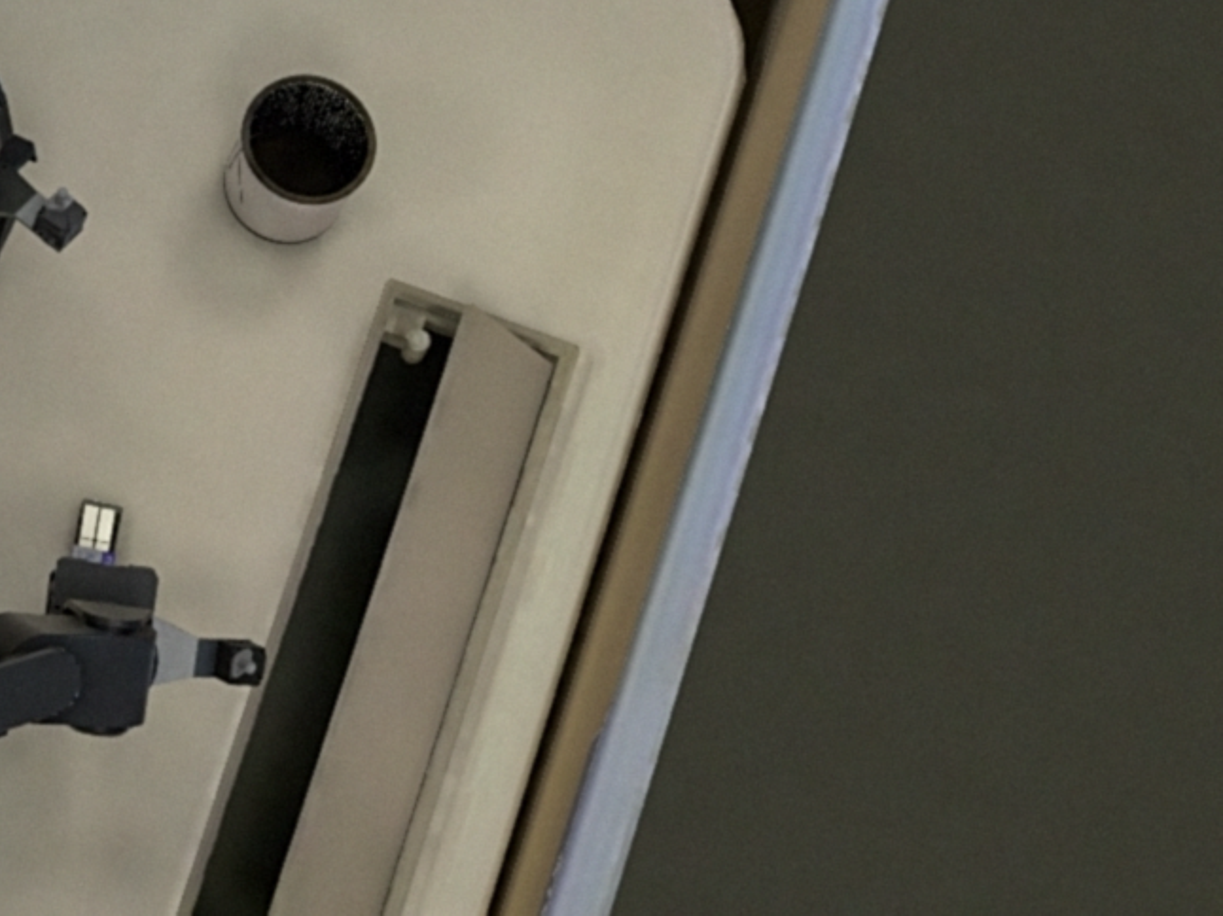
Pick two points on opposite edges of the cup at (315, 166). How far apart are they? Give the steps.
Physical size ≈ 8.6 cm
Opposite edges: (239, 138), (361, 183)
Size in pixels = √((361 − 239)² + (183 − 138)²) = 130 px
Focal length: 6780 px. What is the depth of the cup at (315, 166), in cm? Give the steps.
Distance from the camera = focal length × physical size / size in pixels = 6780 × 8.6 / 130 = 448.5 cm
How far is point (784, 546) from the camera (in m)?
5.322
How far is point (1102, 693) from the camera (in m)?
5.320
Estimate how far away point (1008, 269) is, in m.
5.440
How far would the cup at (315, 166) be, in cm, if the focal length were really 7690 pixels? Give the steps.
Distance from the camera = focal length × physical size / size in pixels = 7690 × 8.6 / 130 = 508.7 cm
